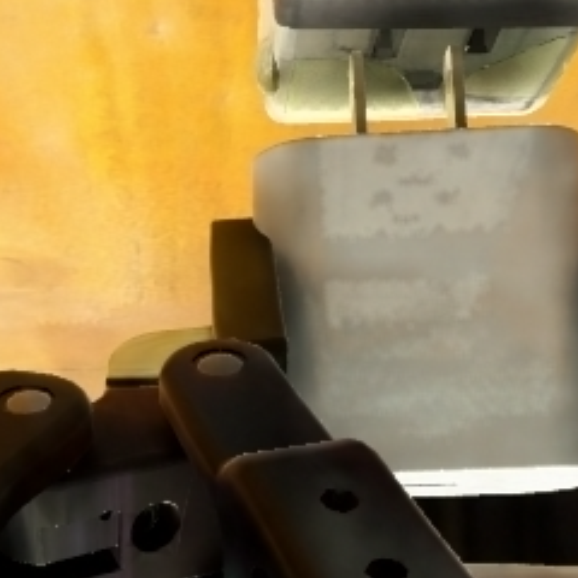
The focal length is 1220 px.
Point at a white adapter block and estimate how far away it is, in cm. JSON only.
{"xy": [453, 246], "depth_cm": 14.4}
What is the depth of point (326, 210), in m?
0.146
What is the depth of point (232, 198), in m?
0.288
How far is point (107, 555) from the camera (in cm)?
12.1
